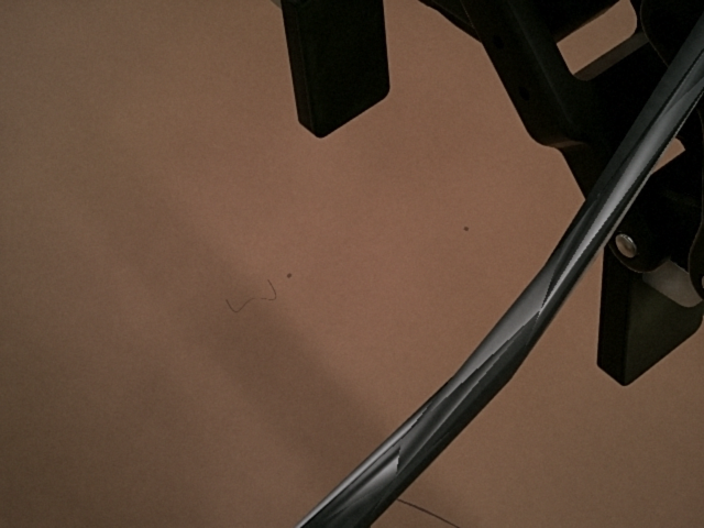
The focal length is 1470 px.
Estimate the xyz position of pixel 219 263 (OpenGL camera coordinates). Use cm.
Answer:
(-5.8, 0.0, -64.5)

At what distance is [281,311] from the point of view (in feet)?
2.05

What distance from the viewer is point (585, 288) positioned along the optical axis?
619 millimetres

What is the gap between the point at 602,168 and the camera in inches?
9.05

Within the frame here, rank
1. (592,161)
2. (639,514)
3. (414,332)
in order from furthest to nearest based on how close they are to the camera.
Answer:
(414,332) → (639,514) → (592,161)

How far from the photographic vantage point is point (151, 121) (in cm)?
70.8

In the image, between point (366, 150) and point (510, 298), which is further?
point (366, 150)

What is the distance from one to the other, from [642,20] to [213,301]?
0.44 meters

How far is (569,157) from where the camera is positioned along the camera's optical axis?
0.774 feet

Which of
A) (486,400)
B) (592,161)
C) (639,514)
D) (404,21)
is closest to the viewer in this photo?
(486,400)

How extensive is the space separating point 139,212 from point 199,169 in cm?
3.6

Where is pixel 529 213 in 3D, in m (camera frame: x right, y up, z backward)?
(0.079, 0.022, -0.650)

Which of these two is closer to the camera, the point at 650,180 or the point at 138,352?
the point at 650,180

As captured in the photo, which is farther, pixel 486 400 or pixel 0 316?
pixel 0 316

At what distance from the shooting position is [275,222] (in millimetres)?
659

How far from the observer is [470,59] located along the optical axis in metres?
0.72

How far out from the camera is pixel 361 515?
16.4cm

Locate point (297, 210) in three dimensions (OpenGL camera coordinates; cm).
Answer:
(-2.5, 2.4, -66.2)

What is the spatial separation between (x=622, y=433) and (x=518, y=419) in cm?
4.0

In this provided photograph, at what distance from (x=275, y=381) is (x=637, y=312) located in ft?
1.17

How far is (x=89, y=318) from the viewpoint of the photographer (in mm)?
631

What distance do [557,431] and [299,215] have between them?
16.1cm

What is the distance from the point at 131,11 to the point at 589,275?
0.954 ft
